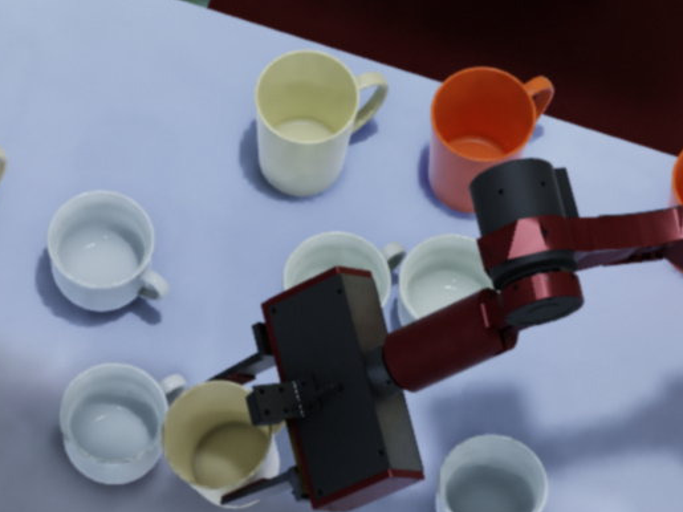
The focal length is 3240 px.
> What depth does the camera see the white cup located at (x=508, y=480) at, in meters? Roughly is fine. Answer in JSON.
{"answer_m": 2.5}
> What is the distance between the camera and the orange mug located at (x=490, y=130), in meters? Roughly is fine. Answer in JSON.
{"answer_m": 2.6}
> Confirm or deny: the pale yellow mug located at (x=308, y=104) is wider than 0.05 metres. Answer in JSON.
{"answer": true}
